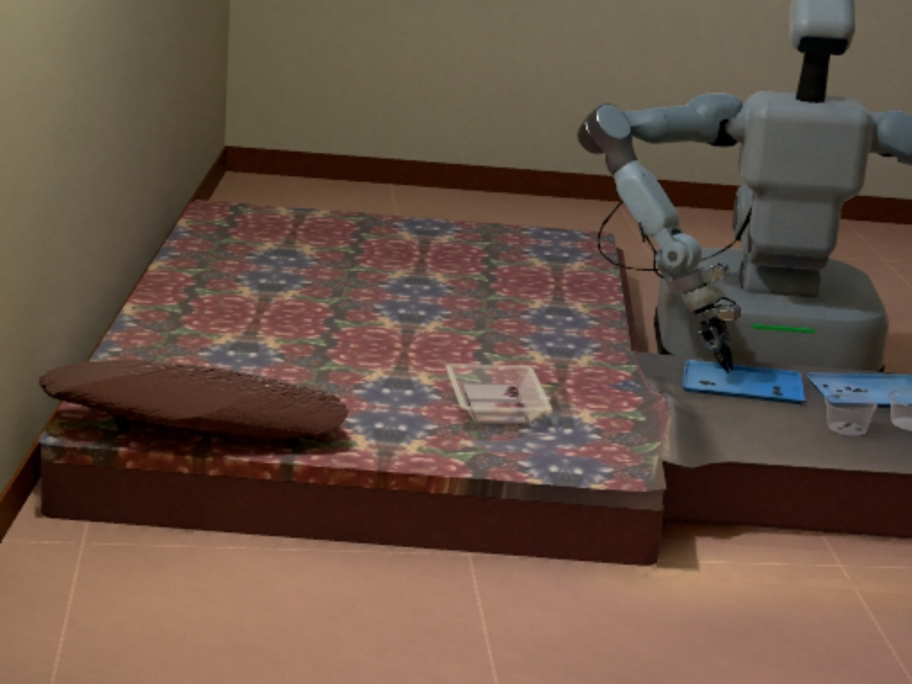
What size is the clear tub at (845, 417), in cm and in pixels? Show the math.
True size ≈ 10.2 cm
Opposite edges: (826, 415), (872, 415)
Size in the image = 872 − 826 = 46 px
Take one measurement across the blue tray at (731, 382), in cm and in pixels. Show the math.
True size ≈ 28.5 cm
Opposite edges: (684, 375), (803, 388)
Size in the image = √((803 − 684)² + (388 − 375)²) = 120 px
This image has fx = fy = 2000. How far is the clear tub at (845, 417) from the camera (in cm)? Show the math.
Distance from the camera = focal length × true size ÷ size in the image = 2000 × 10.2 ÷ 46 = 443.5 cm
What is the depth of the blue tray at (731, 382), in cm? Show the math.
Distance from the camera = focal length × true size ÷ size in the image = 2000 × 28.5 ÷ 120 = 475.0 cm
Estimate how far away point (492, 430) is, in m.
4.396
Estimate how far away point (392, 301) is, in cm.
521.3
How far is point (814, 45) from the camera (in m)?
4.819
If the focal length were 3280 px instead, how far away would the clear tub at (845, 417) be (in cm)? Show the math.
Distance from the camera = focal length × true size ÷ size in the image = 3280 × 10.2 ÷ 46 = 727.3 cm
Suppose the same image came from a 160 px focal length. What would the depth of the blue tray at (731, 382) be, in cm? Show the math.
Distance from the camera = focal length × true size ÷ size in the image = 160 × 28.5 ÷ 120 = 38.0 cm
